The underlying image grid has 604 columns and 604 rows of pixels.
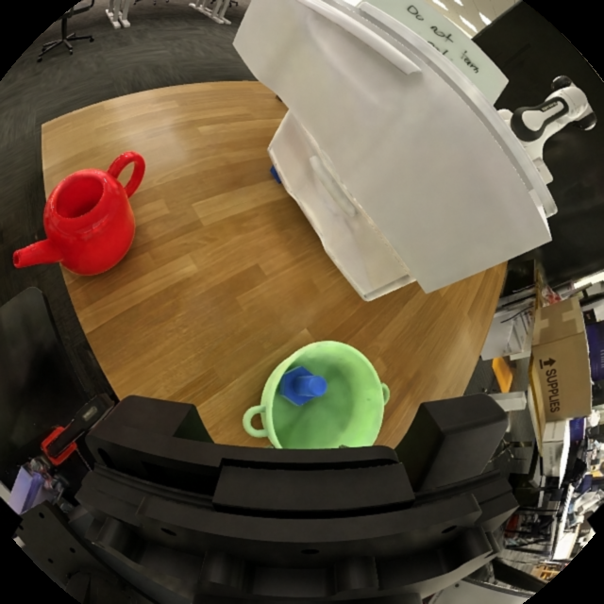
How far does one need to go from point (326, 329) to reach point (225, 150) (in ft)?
1.104

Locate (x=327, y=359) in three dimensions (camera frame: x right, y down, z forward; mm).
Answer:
(34, 76, 336)

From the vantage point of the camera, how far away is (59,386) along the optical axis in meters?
0.176

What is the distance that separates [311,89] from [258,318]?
0.843ft

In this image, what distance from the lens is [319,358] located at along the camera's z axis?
1.094 ft

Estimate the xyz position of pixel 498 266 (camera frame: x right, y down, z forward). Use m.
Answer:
(0.790, -0.142, 0.819)

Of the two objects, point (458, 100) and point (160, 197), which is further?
point (160, 197)

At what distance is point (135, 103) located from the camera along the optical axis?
1.022 ft

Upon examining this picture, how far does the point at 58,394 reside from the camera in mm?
172

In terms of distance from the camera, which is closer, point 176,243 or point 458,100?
point 458,100

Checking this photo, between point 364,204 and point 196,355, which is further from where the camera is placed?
point 196,355

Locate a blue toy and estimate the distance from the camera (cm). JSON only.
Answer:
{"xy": [293, 389], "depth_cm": 29.1}

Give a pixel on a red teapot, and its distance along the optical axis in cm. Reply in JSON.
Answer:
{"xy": [86, 222], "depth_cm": 17.2}

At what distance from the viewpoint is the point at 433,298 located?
505 millimetres

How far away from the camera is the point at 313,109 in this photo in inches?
4.58

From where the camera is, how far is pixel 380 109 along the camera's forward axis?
3.54 inches

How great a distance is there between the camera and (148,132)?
312 mm

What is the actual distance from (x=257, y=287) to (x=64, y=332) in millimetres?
925

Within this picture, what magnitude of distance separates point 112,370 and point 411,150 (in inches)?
12.39
